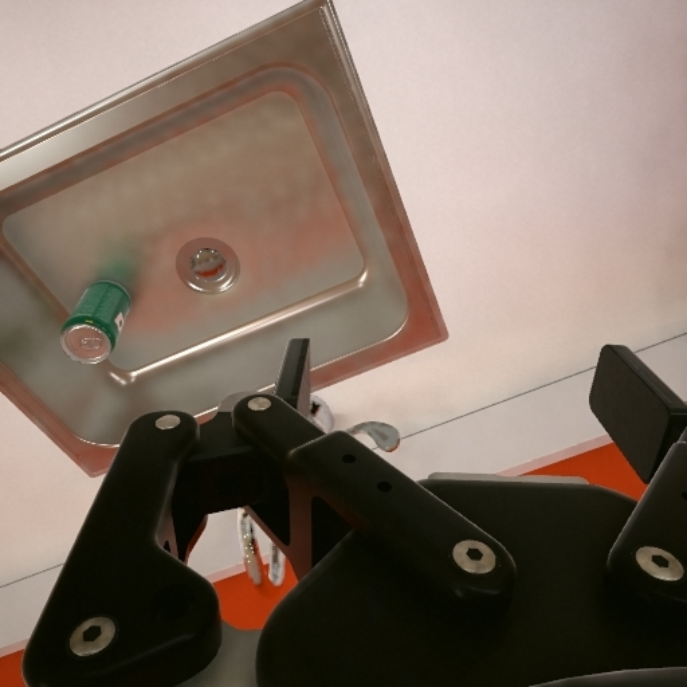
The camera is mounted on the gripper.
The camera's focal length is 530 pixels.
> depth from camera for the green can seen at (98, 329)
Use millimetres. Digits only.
564
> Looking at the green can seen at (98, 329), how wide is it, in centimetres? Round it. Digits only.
5
